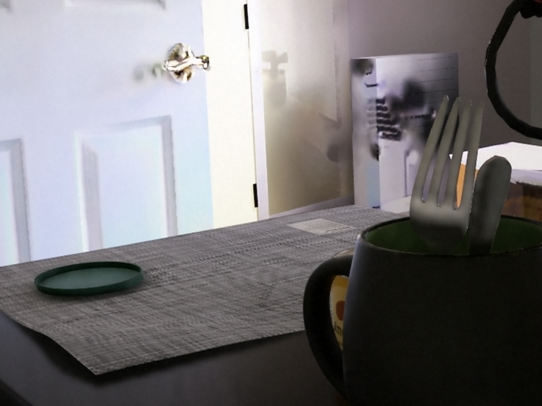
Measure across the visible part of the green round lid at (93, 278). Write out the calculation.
Actual span ≈ 8.6 cm
Edge pixels: (35, 285), (143, 273)
Apparent span = √((143 − 35)² + (285 − 273)²) = 109 px
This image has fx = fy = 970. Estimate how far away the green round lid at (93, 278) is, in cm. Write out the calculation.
Distance = focal length × actual span ÷ apparent span = 970 × 8.6 ÷ 109 = 76.5 cm
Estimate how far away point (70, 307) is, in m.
0.73
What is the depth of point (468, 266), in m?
0.38
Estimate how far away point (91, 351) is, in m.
0.61
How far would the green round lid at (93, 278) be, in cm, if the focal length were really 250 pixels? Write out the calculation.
Distance = focal length × actual span ÷ apparent span = 250 × 8.6 ÷ 109 = 19.7 cm
